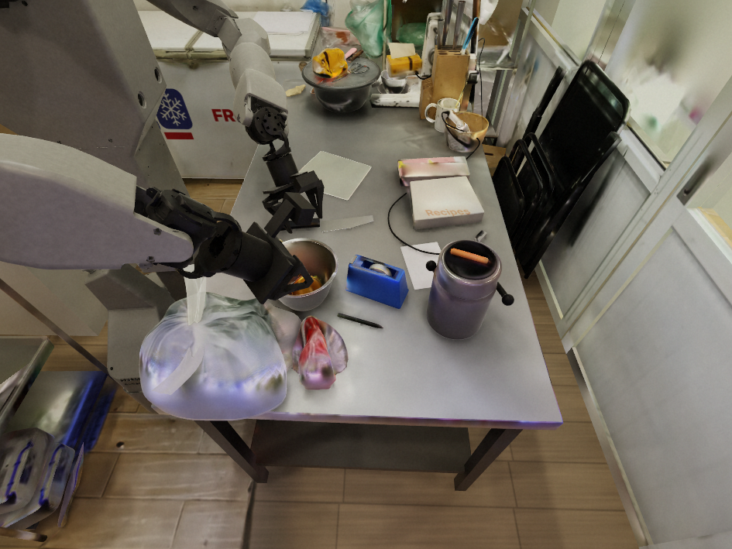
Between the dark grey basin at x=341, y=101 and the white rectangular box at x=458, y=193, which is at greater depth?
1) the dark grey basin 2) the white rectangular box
1
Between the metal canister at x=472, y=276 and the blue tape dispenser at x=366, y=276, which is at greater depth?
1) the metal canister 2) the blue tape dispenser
2
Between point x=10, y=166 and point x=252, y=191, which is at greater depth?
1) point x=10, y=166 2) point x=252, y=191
2
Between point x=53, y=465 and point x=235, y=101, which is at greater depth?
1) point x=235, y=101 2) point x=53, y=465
2
